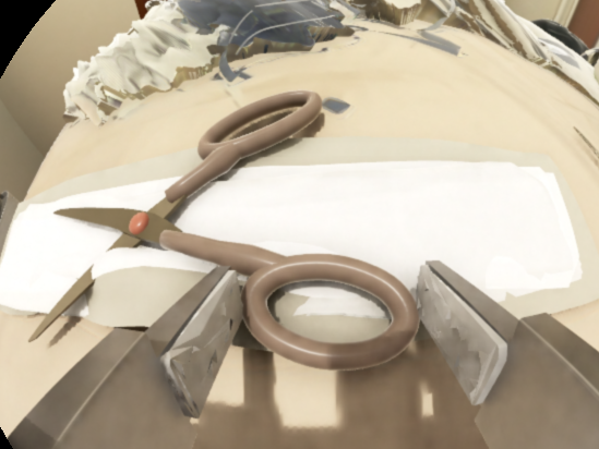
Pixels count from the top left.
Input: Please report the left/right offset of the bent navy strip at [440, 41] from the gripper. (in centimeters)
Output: right 13.8
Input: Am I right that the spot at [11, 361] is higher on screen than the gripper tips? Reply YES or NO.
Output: NO
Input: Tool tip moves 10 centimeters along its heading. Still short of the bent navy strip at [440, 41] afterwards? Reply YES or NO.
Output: YES
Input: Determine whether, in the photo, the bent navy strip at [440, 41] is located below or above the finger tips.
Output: above
